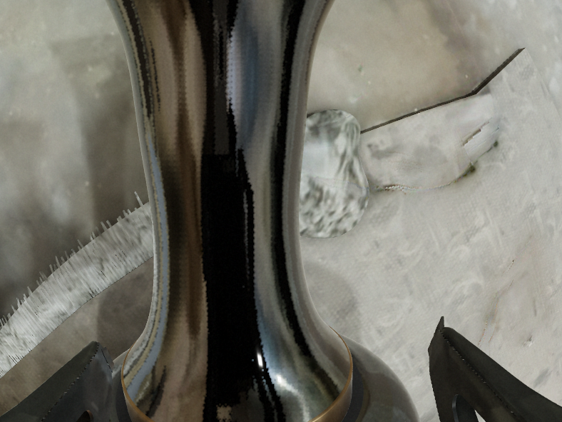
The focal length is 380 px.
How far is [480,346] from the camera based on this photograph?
0.372 m

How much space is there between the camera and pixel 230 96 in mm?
122

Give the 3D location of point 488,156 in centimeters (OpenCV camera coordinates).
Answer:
(20.2, -5.2, 32.9)

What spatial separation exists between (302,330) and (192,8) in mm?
134

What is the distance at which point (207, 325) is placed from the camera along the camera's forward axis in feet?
0.471

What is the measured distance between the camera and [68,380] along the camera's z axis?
73 millimetres

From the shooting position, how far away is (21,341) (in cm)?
29.1

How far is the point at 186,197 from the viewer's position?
0.441 feet

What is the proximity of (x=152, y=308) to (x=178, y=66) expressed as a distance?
107mm

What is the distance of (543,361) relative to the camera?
1.319 feet

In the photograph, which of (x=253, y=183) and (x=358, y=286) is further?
(x=358, y=286)

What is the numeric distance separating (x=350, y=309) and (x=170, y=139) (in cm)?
25.4

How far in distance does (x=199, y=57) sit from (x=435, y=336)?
113 millimetres

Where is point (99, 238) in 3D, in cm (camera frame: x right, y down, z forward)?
(-15.0, 2.3, 28.9)

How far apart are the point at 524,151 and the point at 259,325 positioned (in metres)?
0.341

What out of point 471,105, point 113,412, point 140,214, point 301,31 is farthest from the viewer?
point 471,105

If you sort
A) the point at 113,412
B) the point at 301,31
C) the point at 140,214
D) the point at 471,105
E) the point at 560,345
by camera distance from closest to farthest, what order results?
1. the point at 301,31
2. the point at 113,412
3. the point at 140,214
4. the point at 471,105
5. the point at 560,345

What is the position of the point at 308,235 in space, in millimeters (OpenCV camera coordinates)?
(22, 19, 302)

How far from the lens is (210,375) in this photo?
142mm

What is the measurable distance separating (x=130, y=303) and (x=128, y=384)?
150mm

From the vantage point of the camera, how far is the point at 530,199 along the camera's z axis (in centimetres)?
34.8

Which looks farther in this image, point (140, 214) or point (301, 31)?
point (140, 214)

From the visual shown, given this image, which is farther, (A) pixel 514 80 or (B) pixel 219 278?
(A) pixel 514 80
